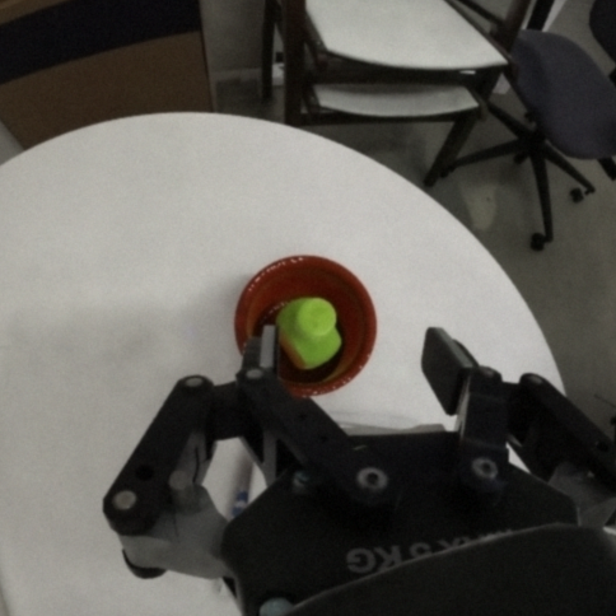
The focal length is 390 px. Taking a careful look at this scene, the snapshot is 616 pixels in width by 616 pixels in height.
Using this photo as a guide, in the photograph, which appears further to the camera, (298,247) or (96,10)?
(96,10)

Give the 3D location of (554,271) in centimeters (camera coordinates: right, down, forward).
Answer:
(90.4, -12.6, 121.8)

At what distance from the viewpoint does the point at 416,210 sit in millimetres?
363

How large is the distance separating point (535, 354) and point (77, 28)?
0.906 metres

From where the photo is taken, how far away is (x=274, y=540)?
64mm

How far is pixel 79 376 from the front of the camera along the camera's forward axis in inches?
11.63

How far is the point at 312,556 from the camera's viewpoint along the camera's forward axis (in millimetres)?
61

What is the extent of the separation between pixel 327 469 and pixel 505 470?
4.0 centimetres

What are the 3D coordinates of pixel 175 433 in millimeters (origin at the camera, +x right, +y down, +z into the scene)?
(-33, 32, 90)

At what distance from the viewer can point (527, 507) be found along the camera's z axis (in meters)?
0.072

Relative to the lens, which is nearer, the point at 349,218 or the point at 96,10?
the point at 349,218

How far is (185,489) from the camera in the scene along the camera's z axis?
0.074m

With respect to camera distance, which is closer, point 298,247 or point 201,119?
point 298,247

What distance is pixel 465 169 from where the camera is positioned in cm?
127.5

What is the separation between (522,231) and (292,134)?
118.3 cm

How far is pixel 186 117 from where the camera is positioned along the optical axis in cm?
36.7

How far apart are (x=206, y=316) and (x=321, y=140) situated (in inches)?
8.36
